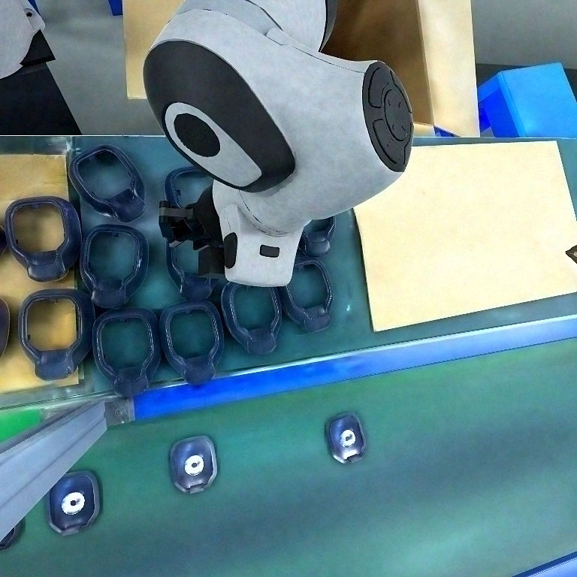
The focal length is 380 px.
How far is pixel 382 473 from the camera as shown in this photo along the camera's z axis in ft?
2.008

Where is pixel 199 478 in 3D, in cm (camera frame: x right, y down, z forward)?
(-12.8, 27.2, 54.1)

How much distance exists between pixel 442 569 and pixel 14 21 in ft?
3.431

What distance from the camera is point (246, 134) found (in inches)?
9.01

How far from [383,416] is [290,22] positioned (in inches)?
22.31

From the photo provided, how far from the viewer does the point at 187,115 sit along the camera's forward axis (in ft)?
0.750

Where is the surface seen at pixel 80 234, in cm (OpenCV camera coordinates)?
(-29.6, -7.7, 53.7)

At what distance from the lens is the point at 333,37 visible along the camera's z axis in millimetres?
1119

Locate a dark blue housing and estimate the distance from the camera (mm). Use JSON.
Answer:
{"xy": [204, 287], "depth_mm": 556}

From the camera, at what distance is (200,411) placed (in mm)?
559

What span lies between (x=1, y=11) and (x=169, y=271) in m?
0.406

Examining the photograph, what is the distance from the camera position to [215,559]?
0.533 metres

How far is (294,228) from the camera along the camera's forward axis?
1.105 ft

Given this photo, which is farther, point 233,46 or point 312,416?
point 312,416

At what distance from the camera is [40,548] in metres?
0.486

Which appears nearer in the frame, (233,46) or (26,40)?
(233,46)

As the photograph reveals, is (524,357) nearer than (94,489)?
No

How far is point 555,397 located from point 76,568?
0.832 meters
